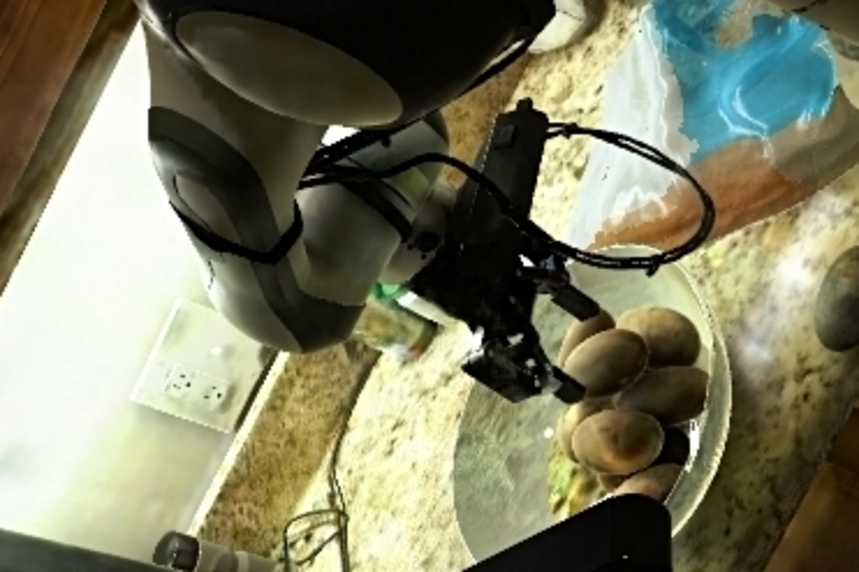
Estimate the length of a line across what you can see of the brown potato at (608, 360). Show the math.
Actual size ≈ 4.9 cm
Endpoints: (590, 338), (630, 386)
Size in the image = sqrt((630 - 590)^2 + (386 - 338)^2) = 62 px
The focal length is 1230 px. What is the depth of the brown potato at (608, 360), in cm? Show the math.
Distance = focal length * actual size / size in the image = 1230 * 4.9 / 62 = 97.2 cm
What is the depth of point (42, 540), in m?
1.142
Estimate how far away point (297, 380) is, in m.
1.394
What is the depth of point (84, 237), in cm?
124.3
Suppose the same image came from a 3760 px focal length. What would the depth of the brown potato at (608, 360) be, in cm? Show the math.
Distance = focal length * actual size / size in the image = 3760 * 4.9 / 62 = 297.2 cm
